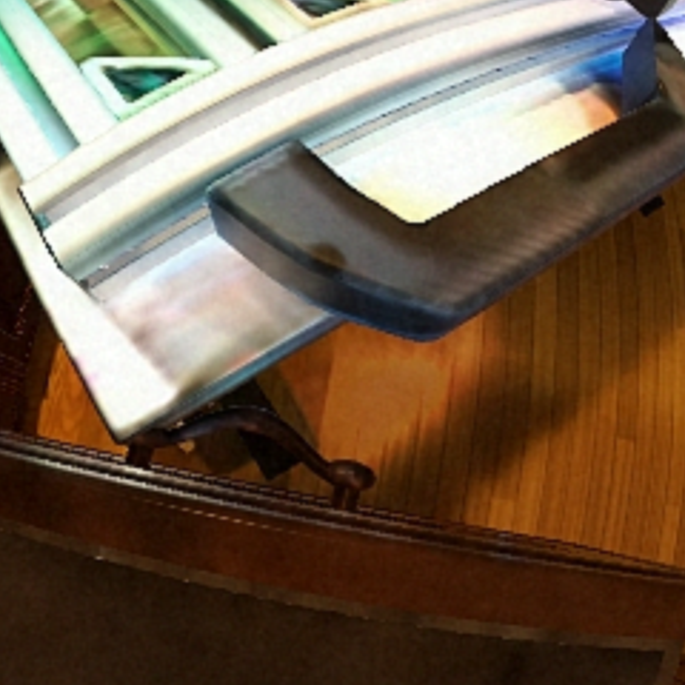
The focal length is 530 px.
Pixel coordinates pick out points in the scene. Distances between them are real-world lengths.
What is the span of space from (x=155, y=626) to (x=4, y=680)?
0.09m

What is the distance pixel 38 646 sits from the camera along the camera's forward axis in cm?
19.3

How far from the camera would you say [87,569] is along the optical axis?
0.21m

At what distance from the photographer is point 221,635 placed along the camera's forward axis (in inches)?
8.16

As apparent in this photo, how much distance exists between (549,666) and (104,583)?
210 millimetres

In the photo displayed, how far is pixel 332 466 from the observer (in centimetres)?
17.7

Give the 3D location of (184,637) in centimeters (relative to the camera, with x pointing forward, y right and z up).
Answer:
(20.5, -6.8, -13.5)

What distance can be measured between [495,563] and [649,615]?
0.05 meters

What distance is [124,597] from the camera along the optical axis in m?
0.21

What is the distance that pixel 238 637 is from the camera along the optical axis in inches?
8.19

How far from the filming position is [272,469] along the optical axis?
836 millimetres

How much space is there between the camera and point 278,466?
838 millimetres

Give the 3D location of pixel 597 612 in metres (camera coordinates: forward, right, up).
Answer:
(0.104, 0.064, -0.059)

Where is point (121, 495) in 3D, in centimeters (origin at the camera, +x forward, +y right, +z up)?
(9.9, -4.6, -3.1)

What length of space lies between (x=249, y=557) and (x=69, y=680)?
0.19m

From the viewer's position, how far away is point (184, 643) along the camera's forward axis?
204 millimetres
